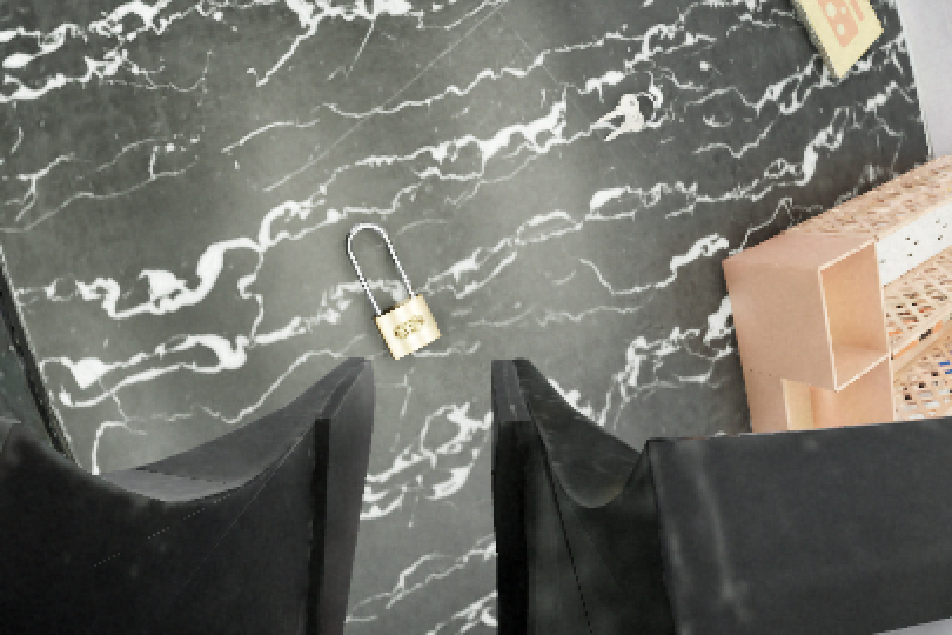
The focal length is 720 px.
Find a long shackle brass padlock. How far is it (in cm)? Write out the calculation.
Position in the image: (391, 323)
Edges: (356, 225), (418, 350)
Size in pixels = sqrt((418 - 356)**2 + (350 - 225)**2) = 140 px
True size ~ 7.5 cm
Depth = focal length * true size / size in pixels = 720 * 7.5 / 140 = 38.6 cm
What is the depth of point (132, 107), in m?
0.335
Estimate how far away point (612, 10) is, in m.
0.441
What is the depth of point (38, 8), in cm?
31.4
